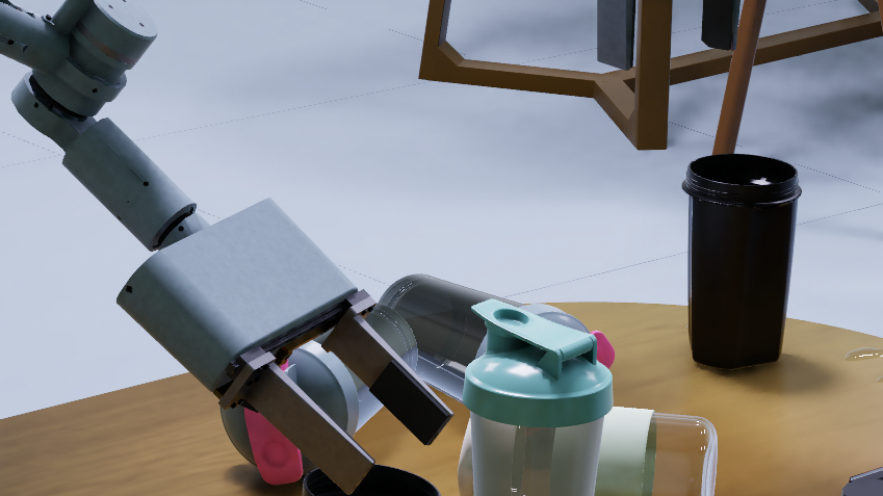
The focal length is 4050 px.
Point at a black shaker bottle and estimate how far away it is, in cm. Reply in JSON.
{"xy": [753, 262], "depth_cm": 293.9}
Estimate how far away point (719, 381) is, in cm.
294.8
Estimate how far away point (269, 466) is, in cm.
270.1
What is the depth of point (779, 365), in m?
2.98
